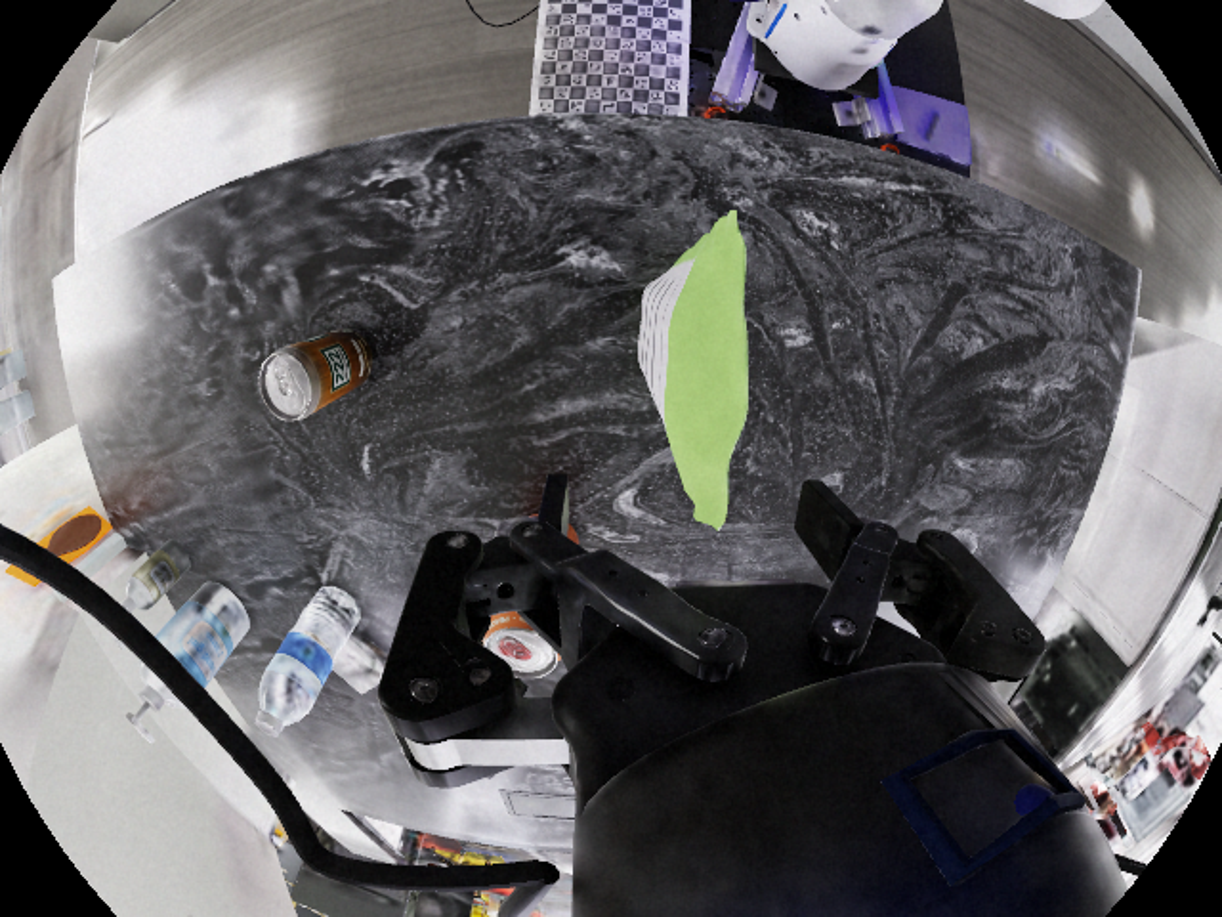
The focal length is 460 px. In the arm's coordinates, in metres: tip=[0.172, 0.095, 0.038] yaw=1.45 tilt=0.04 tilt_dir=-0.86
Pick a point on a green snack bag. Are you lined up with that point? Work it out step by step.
Green snack bag: pixel (686, 354)
Where the gripper would land: (659, 405)
Error right in the picture ≈ 0.006 m
Error up in the picture ≈ 0.039 m
Picture right, in the arm's axes = (cos(yaw), sin(yaw)) = (cos(1.45), sin(1.45)) = (0.121, 0.993)
Picture up, in the arm's axes = (-sin(yaw), cos(yaw)) = (-0.993, 0.121)
Move = error right × picture right + error up × picture up = 0.006 × (0.121, 0.993) + 0.039 × (-0.993, 0.121) = (-0.038, 0.011) m
Target = tip + move = (0.172, 0.095) + (-0.038, 0.011) = (0.134, 0.106) m
Length of the move = √((-0.038)² + 0.011²) = 0.040 m
Lined up (within 0.02 m)? 0.040 ≥ 0.02, so no
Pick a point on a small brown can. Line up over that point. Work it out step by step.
Small brown can: pixel (294, 390)
Where the gripper would land: (659, 405)
Error right in the picture ≈ -0.266 m
Error up in the picture ≈ 0.001 m
Picture right, in the arm's axes = (cos(yaw), sin(yaw)) = (cos(1.45), sin(1.45)) = (0.121, 0.993)
Picture up, in the arm's axes = (-sin(yaw), cos(yaw)) = (-0.993, 0.121)
Move = error right × picture right + error up × picture up = -0.266 × (0.121, 0.993) + 0.001 × (-0.993, 0.121) = (-0.033, -0.264) m
Target = tip + move = (0.172, 0.095) + (-0.033, -0.264) = (0.139, -0.169) m
Length of the move = √((-0.033)² + (-0.264)²) = 0.266 m
Lined up to begin with (within 0.02 m)? 0.266 ≥ 0.02, so no
